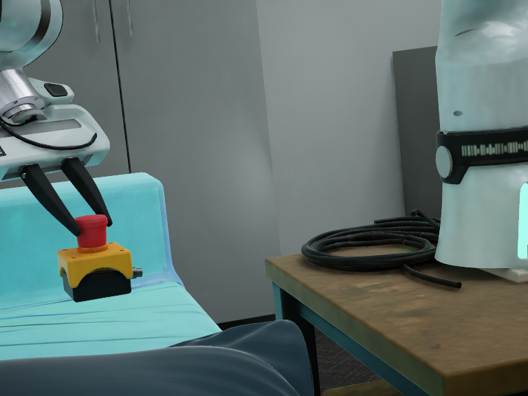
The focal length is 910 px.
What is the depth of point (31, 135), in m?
1.106
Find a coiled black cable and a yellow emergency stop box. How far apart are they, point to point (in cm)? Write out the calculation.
Coiled black cable: at (369, 234), depth ≈ 118.4 cm
Yellow emergency stop box: at (95, 267), depth ≈ 105.9 cm
Gap in the image plane ≈ 33.4 cm
Depth gap = 118.4 - 105.9 = 12.5 cm
Total distance = sqrt(gap in the image plane^2 + depth gap^2) = sqrt(33.4^2 + 12.5^2) = 35.7 cm
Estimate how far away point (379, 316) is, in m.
0.843
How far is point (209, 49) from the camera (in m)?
2.794
